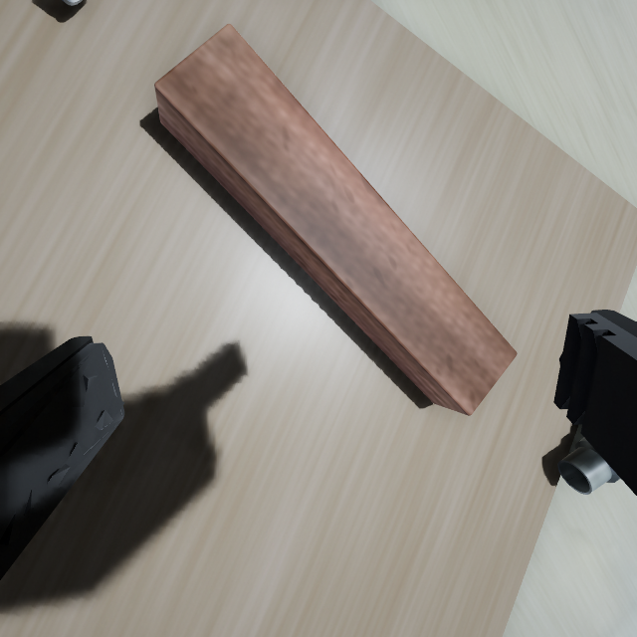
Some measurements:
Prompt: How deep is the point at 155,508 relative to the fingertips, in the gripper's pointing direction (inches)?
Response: 2.8 in.

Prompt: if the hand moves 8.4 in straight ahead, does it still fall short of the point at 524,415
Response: No.

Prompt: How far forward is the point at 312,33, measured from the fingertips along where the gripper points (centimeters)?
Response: 17.7 cm.

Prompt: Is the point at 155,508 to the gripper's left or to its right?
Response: Left.

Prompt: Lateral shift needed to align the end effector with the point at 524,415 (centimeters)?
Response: Right by 11.2 cm.

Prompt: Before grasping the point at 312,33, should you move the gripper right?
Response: No.

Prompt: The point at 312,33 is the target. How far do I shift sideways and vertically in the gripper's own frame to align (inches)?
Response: Left by 0.4 in, then up by 3.4 in.

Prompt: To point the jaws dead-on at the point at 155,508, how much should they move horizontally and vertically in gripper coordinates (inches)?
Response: Left by 3.0 in, then down by 4.3 in.

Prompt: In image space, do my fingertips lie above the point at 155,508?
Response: Yes.

